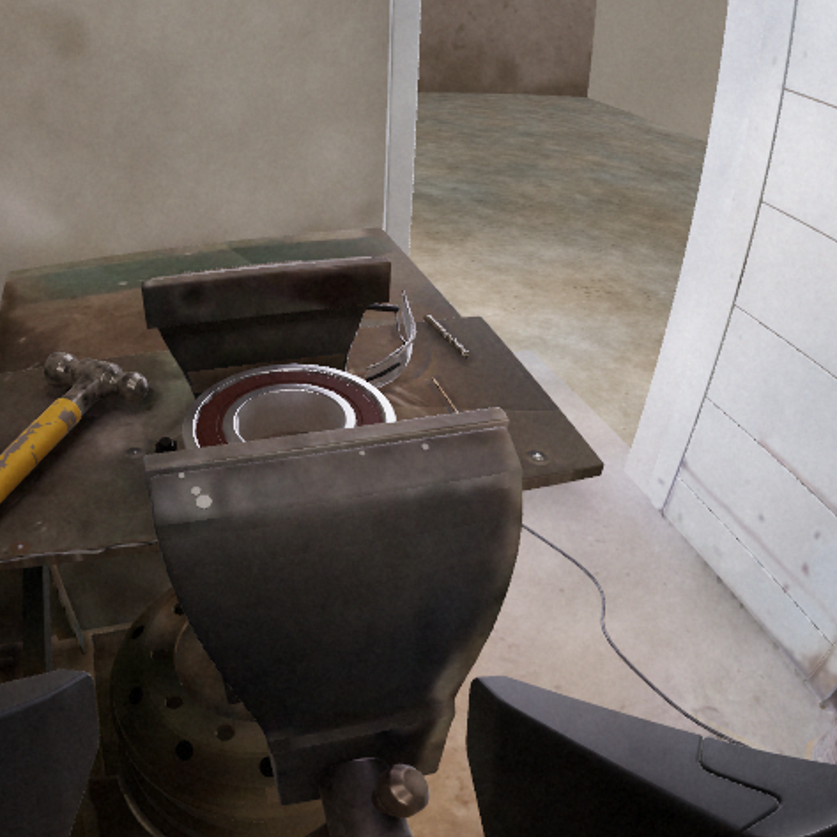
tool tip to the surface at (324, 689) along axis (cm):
15
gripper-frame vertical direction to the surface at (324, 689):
down
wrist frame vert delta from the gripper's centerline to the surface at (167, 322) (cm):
up 8
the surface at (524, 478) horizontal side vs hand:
right
